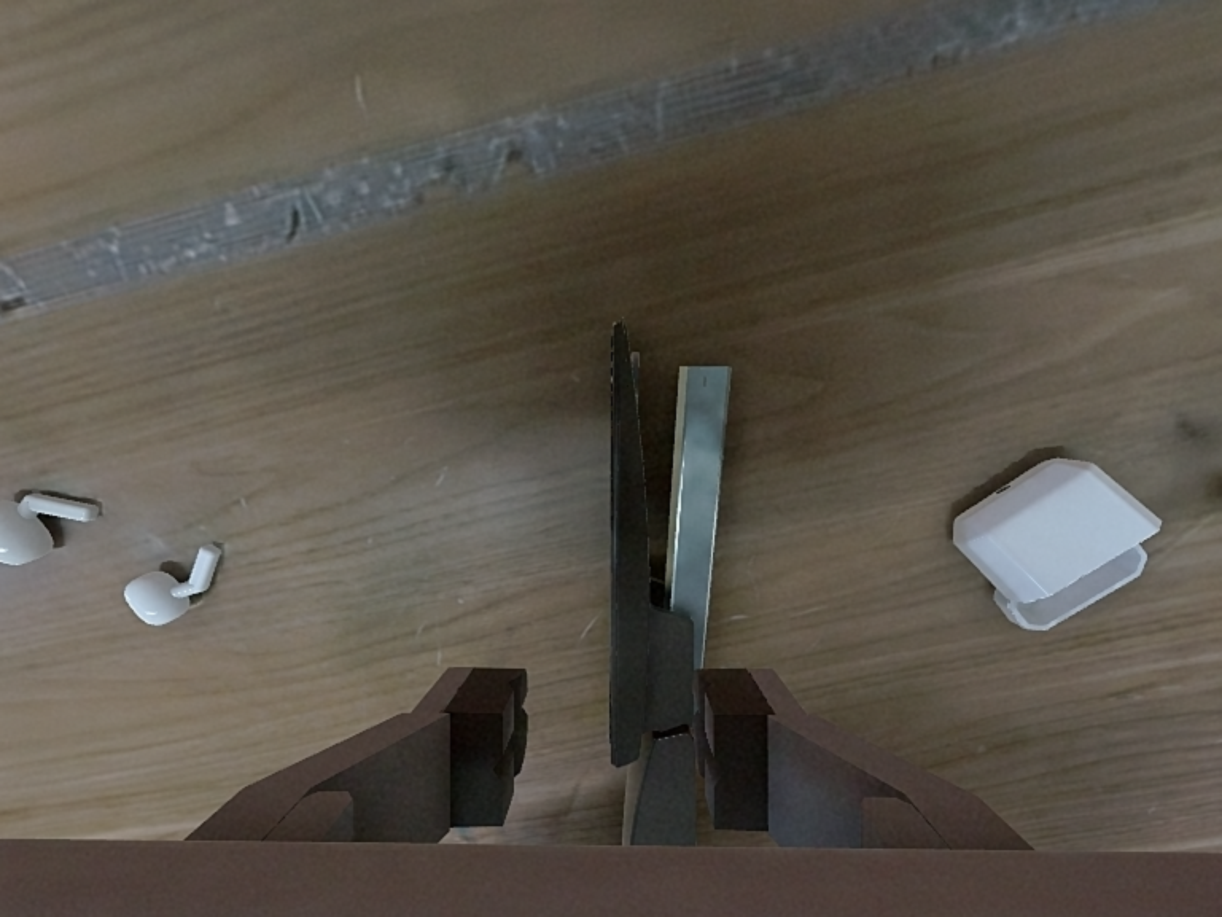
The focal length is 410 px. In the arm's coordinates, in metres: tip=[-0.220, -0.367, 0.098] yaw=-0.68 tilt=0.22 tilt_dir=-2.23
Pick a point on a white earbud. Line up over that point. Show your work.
White earbud: at (23, 535)
Where the gripper would land: (612, 573)
Error right in the picture: about -0.231 m
Error up in the picture: about 0.001 m
Picture right, in the arm's axes = (cos(yaw), sin(yaw)) = (cos(-0.68), sin(-0.68)) = (0.778, -0.629)
Picture up, in the arm's axes = (-sin(yaw), cos(yaw)) = (0.629, 0.778)
Move = error right * picture right + error up * picture up = -0.231 * (0.778, -0.629) + 0.001 * (0.629, 0.778) = (-0.179, 0.146) m
New position = tip + move = (-0.220, -0.367) + (-0.179, 0.146) = (-0.399, -0.221) m
Length of the move = sqrt((-0.179)^2 + 0.146^2) = 0.231 m
Lined up to begin with (within 0.02 m)? 0.231 >= 0.02, so no
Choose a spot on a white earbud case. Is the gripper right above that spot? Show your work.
White earbud case: at (1092, 521)
Where the gripper would land: (612, 573)
Error right in the picture: about 0.163 m
Error up in the picture: about 0.012 m
Picture right, in the arm's axes = (cos(yaw), sin(yaw)) = (cos(-0.68), sin(-0.68)) = (0.778, -0.629)
Picture up, in the arm's axes = (-sin(yaw), cos(yaw)) = (0.629, 0.778)
Move = error right * picture right + error up * picture up = 0.163 * (0.778, -0.629) + 0.012 * (0.629, 0.778) = (0.134, -0.093) m
New position = tip + move = (-0.220, -0.367) + (0.134, -0.093) = (-0.086, -0.460) m
Length of the move = sqrt(0.134^2 + (-0.093)^2) = 0.163 m
Lined up (within 0.02 m)? 0.163 >= 0.02, so no
